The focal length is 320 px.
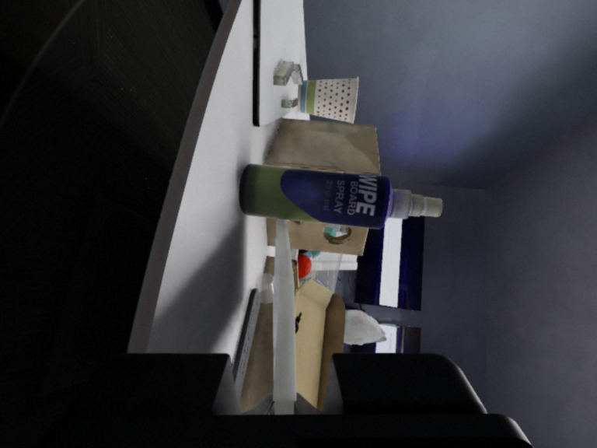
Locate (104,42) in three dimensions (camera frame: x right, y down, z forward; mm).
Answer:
(-697, -653, 1160)

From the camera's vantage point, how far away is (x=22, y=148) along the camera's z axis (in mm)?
898

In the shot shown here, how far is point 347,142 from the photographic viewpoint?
1.435ft

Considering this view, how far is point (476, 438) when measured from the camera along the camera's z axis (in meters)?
0.038

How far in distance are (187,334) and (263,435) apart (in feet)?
0.647

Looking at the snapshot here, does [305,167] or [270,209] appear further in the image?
[305,167]

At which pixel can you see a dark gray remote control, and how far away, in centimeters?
(249,323), 37.1 centimeters

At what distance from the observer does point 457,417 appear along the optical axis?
4.0cm

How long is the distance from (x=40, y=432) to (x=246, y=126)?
1349mm

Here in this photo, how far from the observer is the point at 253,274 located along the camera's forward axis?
0.402 meters

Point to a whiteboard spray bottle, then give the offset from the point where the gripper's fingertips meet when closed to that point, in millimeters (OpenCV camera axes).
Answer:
(309,201), offset (17, -102, 142)

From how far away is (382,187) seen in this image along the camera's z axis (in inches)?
11.34

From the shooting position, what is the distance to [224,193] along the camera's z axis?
10.21 inches

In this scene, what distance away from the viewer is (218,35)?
0.767 ft

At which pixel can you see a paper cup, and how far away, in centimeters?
[327,94], 62.1 centimeters

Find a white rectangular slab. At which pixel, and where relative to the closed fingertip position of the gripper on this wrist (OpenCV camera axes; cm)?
(284,366), offset (0.1, -1.8, -0.5)

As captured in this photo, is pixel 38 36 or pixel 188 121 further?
pixel 38 36

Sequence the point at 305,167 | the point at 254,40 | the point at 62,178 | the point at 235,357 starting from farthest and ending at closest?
the point at 62,178
the point at 305,167
the point at 235,357
the point at 254,40

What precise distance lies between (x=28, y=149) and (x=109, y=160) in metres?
0.338

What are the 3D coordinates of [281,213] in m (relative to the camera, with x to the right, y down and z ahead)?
(-0.016, -0.010, 0.302)

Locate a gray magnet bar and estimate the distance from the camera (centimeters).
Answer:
(286, 74), 36.9 centimeters

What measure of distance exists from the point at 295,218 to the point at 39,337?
114.0 cm
